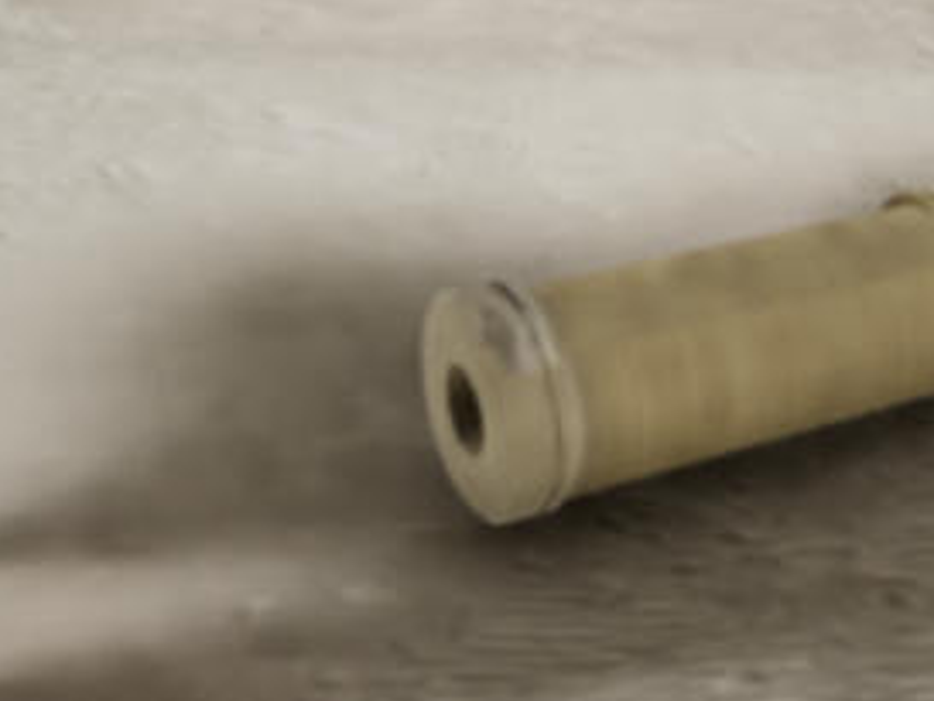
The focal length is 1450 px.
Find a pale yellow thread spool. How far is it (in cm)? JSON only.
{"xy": [761, 326], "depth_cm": 11.7}
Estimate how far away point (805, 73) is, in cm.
20.1
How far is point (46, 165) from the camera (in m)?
0.160
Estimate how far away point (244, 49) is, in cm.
18.7
